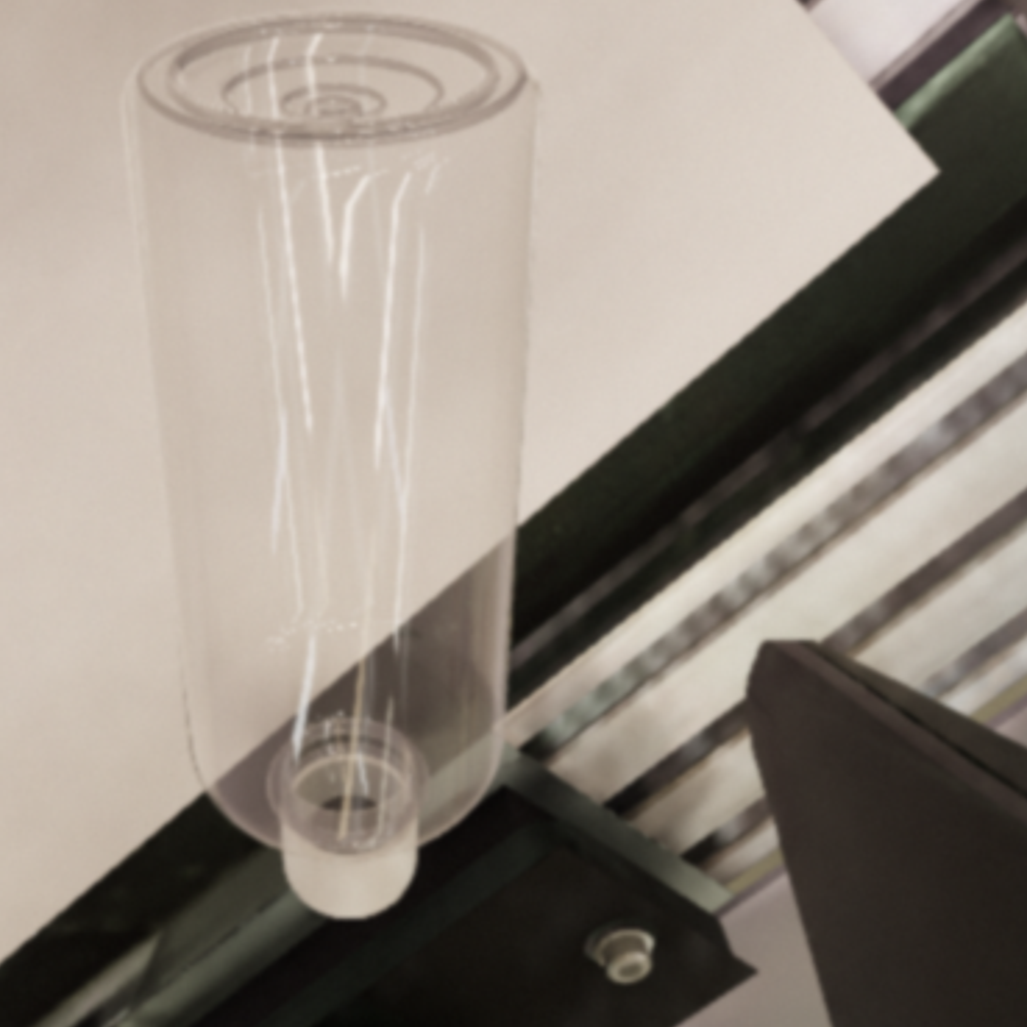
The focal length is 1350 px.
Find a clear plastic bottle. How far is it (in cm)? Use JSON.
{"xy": [288, 538], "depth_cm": 19.2}
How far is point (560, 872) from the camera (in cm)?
28.2
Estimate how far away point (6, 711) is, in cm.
27.6
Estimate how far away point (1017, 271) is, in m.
0.264
